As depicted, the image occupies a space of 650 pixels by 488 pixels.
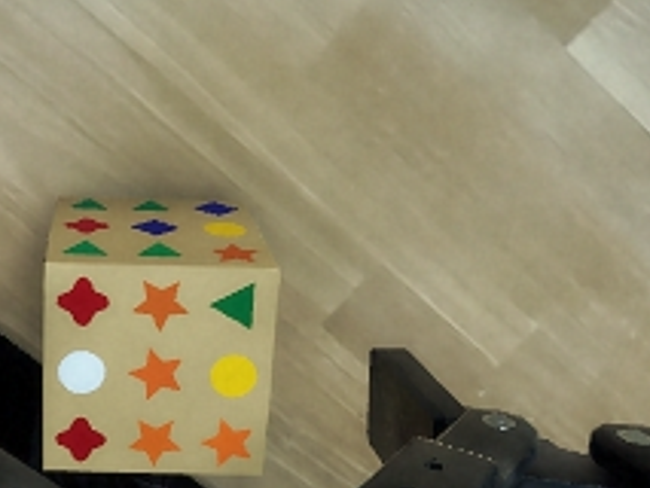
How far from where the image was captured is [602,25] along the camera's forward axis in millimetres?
257

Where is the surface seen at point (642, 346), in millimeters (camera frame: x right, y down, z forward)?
(95, 31, 297)

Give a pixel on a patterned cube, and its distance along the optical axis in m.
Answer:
(126, 297), 0.191 m

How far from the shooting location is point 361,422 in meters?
0.284

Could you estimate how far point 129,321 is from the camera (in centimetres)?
19.3

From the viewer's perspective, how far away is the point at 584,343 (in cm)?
29.2

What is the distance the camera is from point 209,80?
0.234m

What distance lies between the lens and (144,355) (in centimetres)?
19.7

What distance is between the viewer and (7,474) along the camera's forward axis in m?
0.103

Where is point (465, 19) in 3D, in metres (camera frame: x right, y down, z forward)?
(0.038, -0.065, 0.247)

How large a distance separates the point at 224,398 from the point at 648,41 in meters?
0.161

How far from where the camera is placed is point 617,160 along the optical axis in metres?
0.273

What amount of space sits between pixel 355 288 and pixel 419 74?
6.8cm
